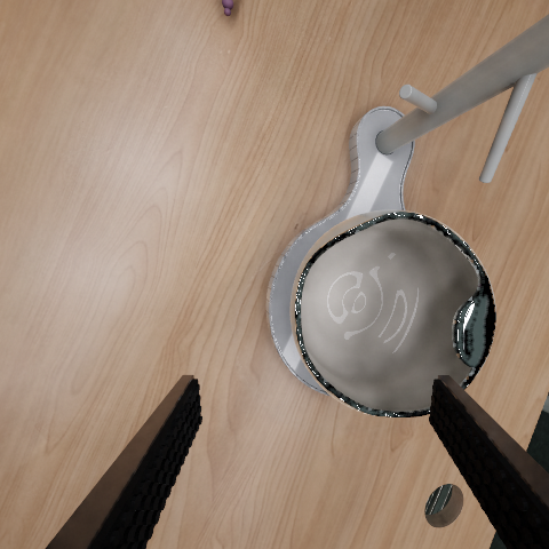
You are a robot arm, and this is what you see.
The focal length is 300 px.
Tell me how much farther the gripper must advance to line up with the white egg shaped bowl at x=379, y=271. 127 mm
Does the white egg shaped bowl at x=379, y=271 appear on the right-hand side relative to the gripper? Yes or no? yes
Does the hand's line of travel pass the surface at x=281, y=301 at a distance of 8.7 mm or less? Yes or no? no
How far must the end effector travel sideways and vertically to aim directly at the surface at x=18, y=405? left: 210 mm, down: 64 mm
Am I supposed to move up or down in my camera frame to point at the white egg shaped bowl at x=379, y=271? up
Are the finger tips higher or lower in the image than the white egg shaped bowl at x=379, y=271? lower
